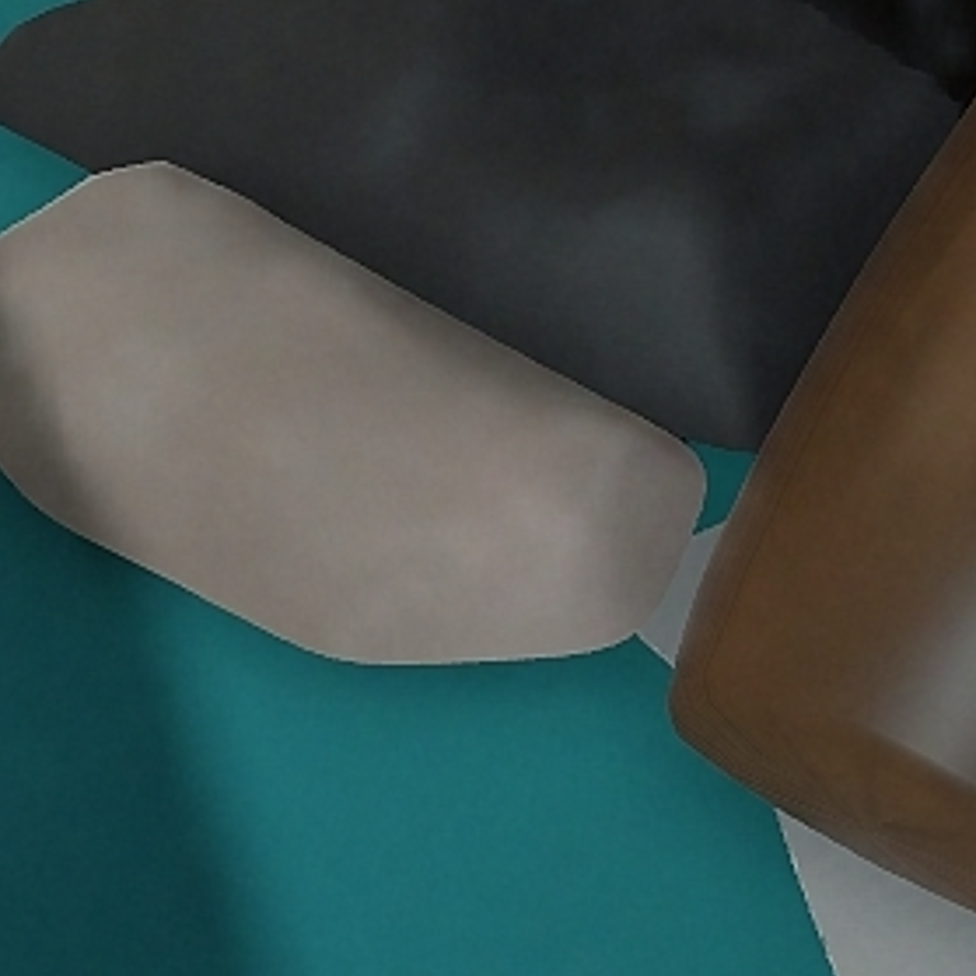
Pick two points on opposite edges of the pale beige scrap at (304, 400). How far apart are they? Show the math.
True span: about 4.2 cm
Edge pixels: (198, 594), (375, 273)
Span in the image = sqrt((375 - 198)^2 + (594 - 273)^2) = 367 px
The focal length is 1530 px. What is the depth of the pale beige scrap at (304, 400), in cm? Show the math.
Depth = focal length * true span / span in the image = 1530 * 4.2 / 367 = 17.5 cm
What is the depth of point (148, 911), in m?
0.147
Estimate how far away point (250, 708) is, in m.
0.162
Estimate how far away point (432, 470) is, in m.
0.160
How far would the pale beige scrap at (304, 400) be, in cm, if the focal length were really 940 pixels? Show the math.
Depth = focal length * true span / span in the image = 940 * 4.2 / 367 = 10.8 cm
